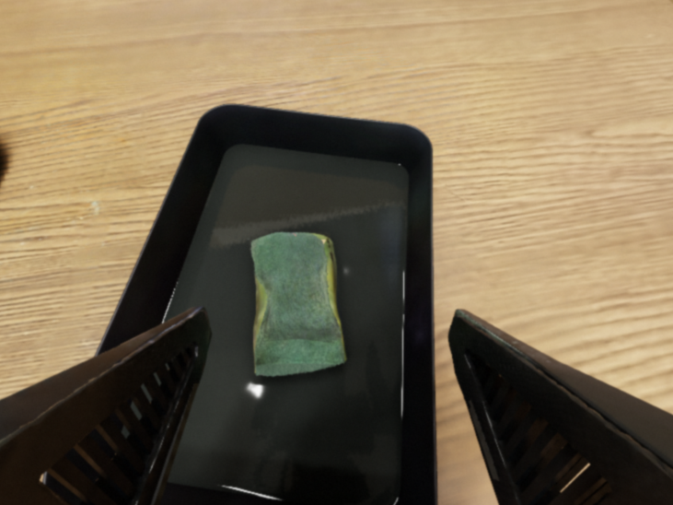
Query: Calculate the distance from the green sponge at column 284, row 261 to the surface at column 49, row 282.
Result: About 7.3 inches
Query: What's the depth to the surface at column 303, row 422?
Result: About 6.4 inches
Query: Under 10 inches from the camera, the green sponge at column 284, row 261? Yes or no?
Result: Yes
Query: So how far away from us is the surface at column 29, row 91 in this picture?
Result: About 10.6 inches
